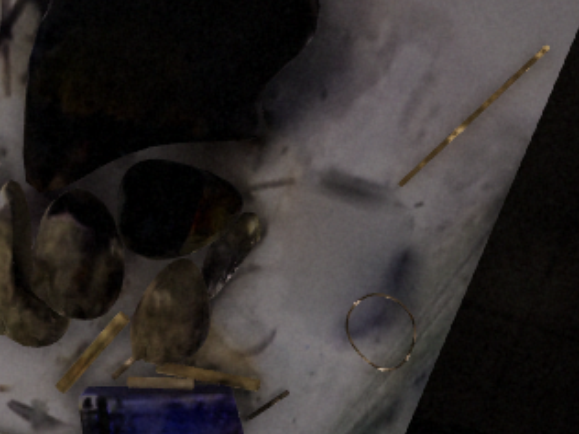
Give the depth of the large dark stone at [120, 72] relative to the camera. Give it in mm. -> About 223 millimetres
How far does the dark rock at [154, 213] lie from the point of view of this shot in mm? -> About 216 millimetres
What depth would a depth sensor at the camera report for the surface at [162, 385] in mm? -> About 248 millimetres
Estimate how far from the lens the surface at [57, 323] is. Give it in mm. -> About 219 millimetres
